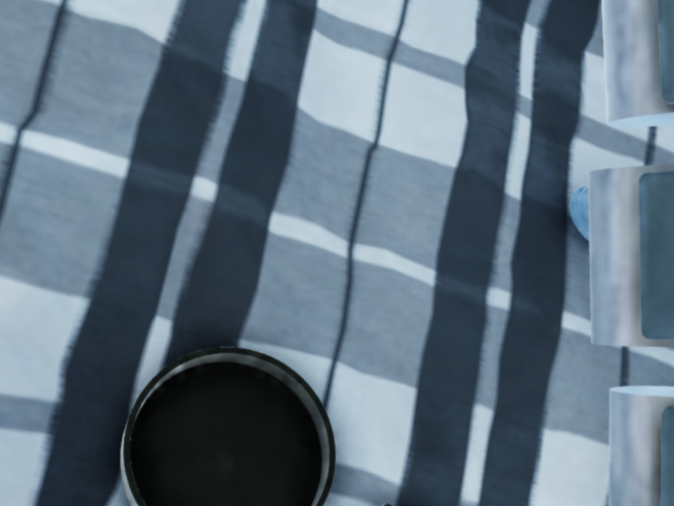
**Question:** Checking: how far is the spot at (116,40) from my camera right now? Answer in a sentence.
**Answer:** The spot at (116,40) appears at a camera distance of 6.4 inches.

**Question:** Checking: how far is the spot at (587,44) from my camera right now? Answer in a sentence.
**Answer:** The spot at (587,44) appears at a camera distance of 8.5 inches.

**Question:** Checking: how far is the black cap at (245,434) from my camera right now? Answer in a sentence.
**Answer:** The black cap at (245,434) appears at a camera distance of 6.2 inches.

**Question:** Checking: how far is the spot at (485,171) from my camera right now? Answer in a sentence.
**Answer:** The spot at (485,171) appears at a camera distance of 7.6 inches.

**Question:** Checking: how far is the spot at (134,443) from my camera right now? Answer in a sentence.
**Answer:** The spot at (134,443) appears at a camera distance of 6.0 inches.

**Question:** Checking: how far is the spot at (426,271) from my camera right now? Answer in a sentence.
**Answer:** The spot at (426,271) appears at a camera distance of 7.3 inches.

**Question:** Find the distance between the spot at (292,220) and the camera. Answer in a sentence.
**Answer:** The spot at (292,220) appears at a camera distance of 6.9 inches.

